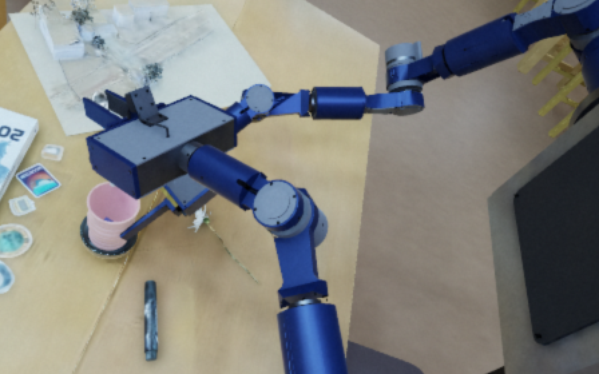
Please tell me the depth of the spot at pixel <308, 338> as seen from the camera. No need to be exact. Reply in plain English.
0.46 m or so.

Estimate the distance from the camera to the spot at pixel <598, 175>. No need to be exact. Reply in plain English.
About 0.53 m from the camera.

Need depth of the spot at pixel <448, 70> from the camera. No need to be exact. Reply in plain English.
Estimated at 0.89 m.

